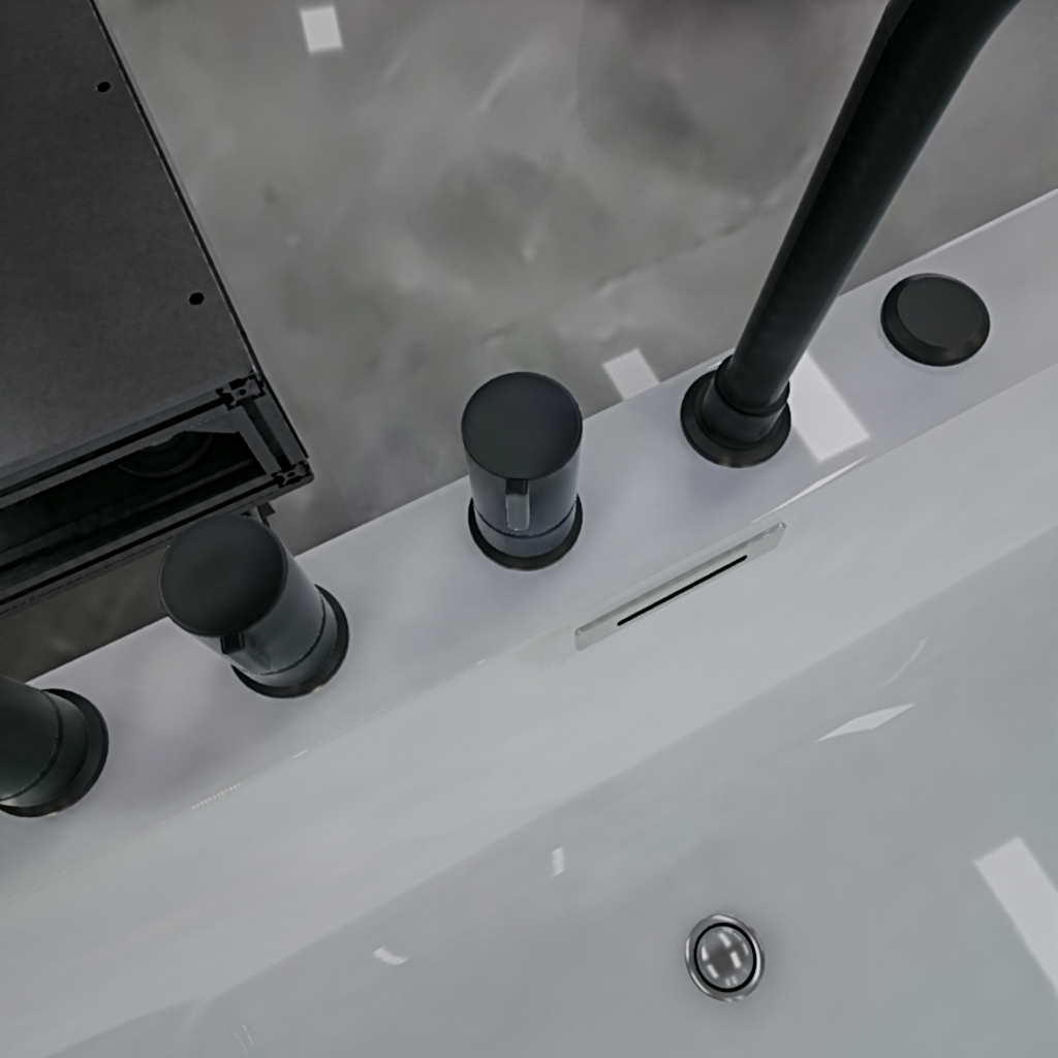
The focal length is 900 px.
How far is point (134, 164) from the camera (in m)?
0.609
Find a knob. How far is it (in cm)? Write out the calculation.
Pixel: (541, 453)
Edges: (467, 464), (579, 464)
Size in pixels = 579 − 467 = 112 px
True size ≈ 3.7 cm
Depth = focal length × true size / size in pixels = 900 × 3.7 / 112 = 29.7 cm
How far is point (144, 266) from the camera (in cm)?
57.9
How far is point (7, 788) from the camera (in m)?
0.289
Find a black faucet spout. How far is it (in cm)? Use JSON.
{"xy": [861, 142], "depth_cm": 22.1}
